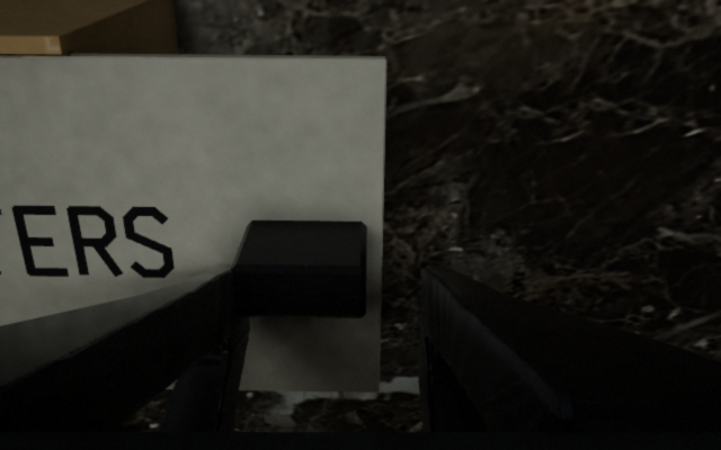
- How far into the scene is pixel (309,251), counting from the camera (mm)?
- About 112 mm from the camera.
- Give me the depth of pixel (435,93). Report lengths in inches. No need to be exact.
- I'd say 7 in.
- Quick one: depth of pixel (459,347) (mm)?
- Around 76 mm.
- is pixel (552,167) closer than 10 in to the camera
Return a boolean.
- true
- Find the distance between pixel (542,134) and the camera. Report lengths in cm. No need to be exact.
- Its depth is about 19 cm.
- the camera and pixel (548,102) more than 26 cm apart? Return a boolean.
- false
